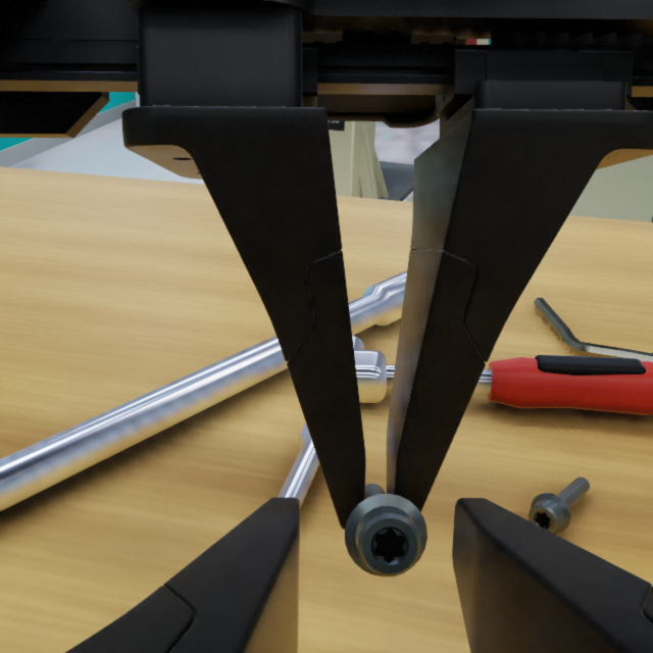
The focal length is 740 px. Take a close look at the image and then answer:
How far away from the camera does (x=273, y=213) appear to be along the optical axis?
106 mm

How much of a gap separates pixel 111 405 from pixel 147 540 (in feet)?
0.27

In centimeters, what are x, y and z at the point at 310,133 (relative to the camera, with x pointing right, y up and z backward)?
(-0.2, 2.6, -10.1)

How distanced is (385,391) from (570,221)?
30.6 centimetres

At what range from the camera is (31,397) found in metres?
0.30

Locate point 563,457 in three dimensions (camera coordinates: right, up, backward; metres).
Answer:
(0.088, -0.049, -0.274)

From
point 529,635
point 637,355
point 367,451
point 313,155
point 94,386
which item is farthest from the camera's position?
point 637,355

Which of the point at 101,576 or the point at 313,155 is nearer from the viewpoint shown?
the point at 313,155

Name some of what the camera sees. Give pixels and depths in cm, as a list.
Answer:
- bolt (379, 525): 11.1 cm
- red-handled ratchet (583, 377): 29.1 cm
- small bent allen key (564, 333): 36.0 cm

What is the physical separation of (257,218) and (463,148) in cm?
3.1

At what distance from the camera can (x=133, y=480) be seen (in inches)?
10.04

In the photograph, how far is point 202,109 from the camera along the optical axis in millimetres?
99

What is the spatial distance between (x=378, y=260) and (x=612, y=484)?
230mm

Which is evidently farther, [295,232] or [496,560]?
[295,232]

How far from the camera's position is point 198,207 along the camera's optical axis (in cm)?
54.9

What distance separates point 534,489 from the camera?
256mm

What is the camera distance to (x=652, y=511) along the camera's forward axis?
9.73 inches

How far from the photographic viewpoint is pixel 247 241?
0.11 meters
